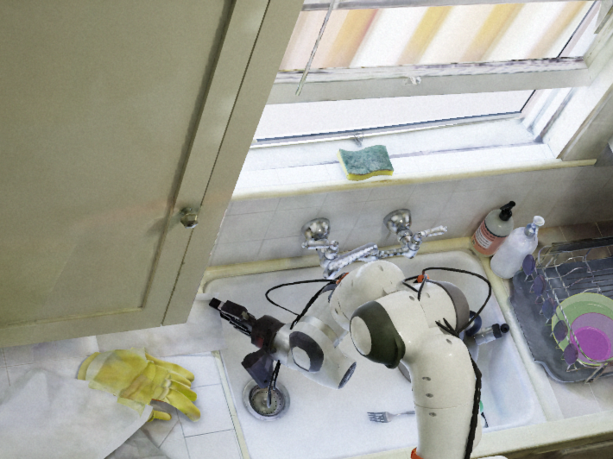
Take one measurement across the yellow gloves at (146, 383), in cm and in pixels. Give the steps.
True size ≈ 26.1 cm
Endpoints: (91, 354), (201, 413)
Size in the image = √((201 − 91)² + (413 − 354)²) = 125 px
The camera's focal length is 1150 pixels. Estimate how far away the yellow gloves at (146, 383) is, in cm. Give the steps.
Distance from the camera = focal length × true size / size in the image = 1150 × 26.1 / 125 = 240.1 cm
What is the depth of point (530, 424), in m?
2.63
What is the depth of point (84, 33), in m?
1.38
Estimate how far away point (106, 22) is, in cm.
137.5
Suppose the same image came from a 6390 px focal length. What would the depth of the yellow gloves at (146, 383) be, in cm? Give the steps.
Distance from the camera = focal length × true size / size in the image = 6390 × 26.1 / 125 = 1334.2 cm
